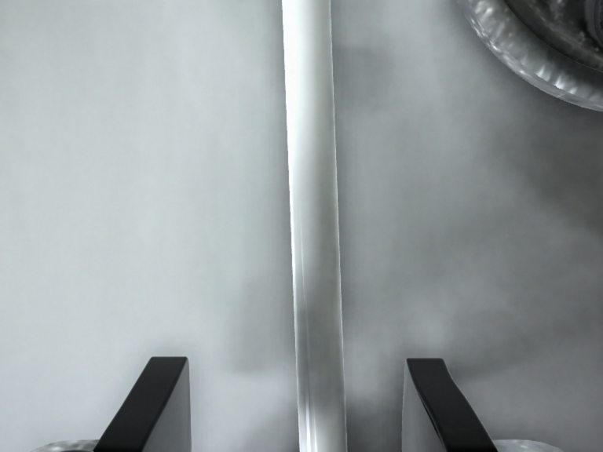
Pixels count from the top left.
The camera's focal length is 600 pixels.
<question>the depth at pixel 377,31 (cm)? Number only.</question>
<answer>13.1</answer>
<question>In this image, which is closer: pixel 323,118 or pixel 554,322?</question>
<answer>pixel 323,118</answer>
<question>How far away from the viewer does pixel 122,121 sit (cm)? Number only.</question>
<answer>13.3</answer>
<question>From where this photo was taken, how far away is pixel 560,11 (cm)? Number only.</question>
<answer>12.0</answer>
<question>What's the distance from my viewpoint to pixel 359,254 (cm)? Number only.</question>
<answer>13.6</answer>
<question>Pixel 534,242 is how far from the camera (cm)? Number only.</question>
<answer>13.5</answer>
